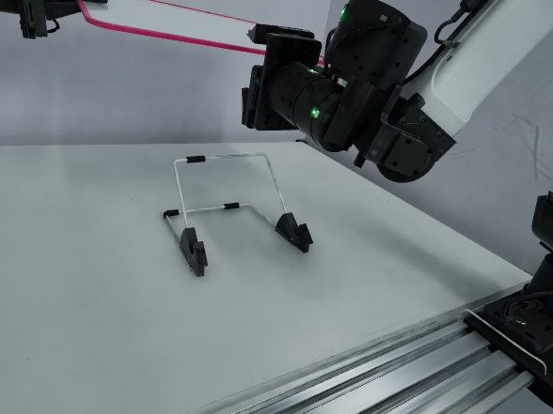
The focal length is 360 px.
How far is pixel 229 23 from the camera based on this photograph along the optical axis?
26.21 inches

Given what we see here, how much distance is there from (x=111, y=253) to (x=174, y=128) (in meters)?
0.530

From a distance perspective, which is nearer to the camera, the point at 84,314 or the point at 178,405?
the point at 178,405

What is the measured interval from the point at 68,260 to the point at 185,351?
0.211 meters

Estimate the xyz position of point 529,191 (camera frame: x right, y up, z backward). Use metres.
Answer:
(0.444, 0.026, -0.640)

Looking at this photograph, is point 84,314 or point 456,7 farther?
point 456,7

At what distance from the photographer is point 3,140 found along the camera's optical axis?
76.5cm

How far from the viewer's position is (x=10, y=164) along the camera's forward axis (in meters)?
0.673

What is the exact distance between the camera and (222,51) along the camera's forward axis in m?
0.911

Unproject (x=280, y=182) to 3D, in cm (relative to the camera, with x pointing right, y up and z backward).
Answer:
(0.9, 5.3, -79.4)

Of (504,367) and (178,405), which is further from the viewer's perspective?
(504,367)

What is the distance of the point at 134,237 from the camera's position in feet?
1.717

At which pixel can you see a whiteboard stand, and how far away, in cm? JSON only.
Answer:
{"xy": [301, 234], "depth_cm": 54.5}

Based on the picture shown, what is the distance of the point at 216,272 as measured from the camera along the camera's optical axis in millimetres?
478

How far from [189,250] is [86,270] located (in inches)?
4.88

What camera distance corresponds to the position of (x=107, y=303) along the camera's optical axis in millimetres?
400

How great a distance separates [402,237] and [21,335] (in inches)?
22.12

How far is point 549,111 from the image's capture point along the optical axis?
600 millimetres
